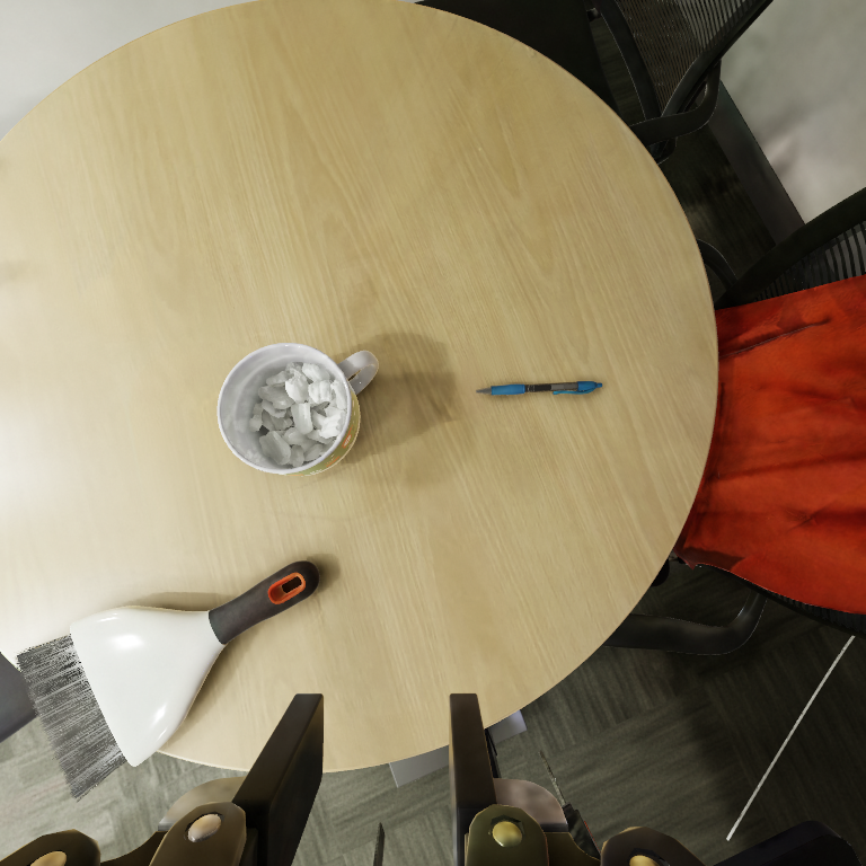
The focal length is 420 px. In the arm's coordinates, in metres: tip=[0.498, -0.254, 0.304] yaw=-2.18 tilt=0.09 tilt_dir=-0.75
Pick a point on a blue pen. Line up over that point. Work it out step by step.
Blue pen: at (551, 387)
Going straight down, the gripper lands at: (417, 558)
Offset right in the picture: about 0.146 m
Offset up in the picture: about 0.182 m
Picture right, in the arm's axes = (cos(yaw), sin(yaw)) = (cos(-2.18), sin(-2.18)) = (-0.572, -0.820)
Picture up, in the arm's axes = (-sin(yaw), cos(yaw)) = (0.820, -0.572)
Move = offset right * picture right + offset up * picture up = 0.146 * (-0.572, -0.820) + 0.182 * (0.820, -0.572) = (0.066, -0.224) m
Goal = tip + move = (0.498, -0.254) + (0.066, -0.224) = (0.564, -0.478) m
Length of the move = sqrt(0.066^2 + (-0.224)^2) = 0.234 m
Lined up before the move (within 0.02 m)? 0.234 >= 0.02, so no
